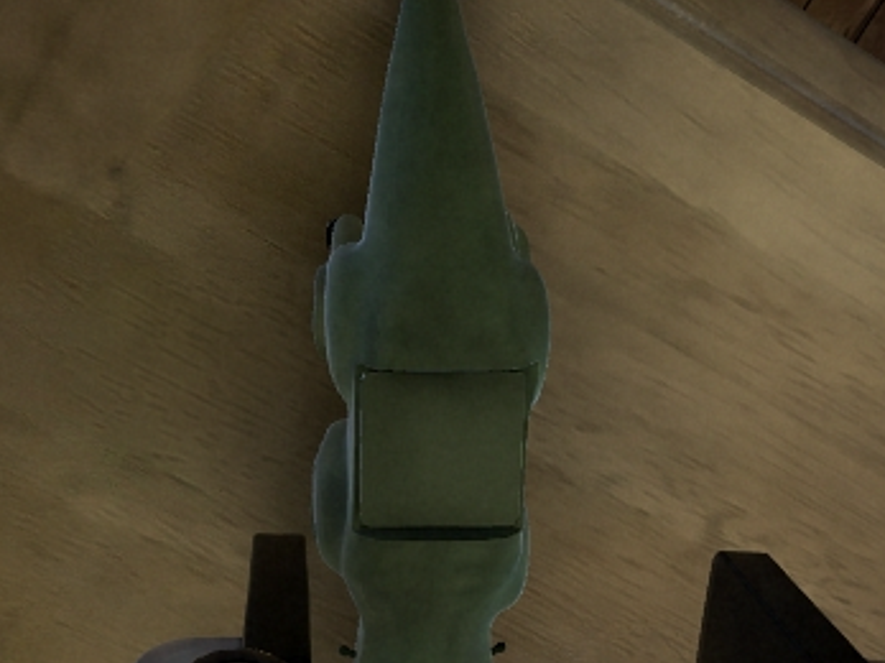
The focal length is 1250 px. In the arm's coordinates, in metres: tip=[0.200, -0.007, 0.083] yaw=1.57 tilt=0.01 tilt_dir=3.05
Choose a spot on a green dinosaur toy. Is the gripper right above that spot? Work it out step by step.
Green dinosaur toy: at (475, 299)
Spot straight below the gripper: (445, 458)
Offset right in the image ~ 0.002 m
Offset up in the image ~ 0.029 m
Image right, in the arm's axes = (cos(yaw), sin(yaw)) = (cos(1.57), sin(1.57)) = (0.001, 1.000)
Image up, in the arm's axes = (-sin(yaw), cos(yaw)) = (-1.000, 0.001)
Move = offset right * image right + offset up * image up = 0.002 * (0.001, 1.000) + 0.029 * (-1.000, 0.001) = (-0.029, 0.002) m
Goal = tip + move = (0.200, -0.007) + (-0.029, 0.002) = (0.171, -0.005) m
Distance to move = sqrt((-0.029)**2 + 0.002**2) = 0.029 m
Lined up (within 0.02 m)? 0.029 >= 0.02, so no
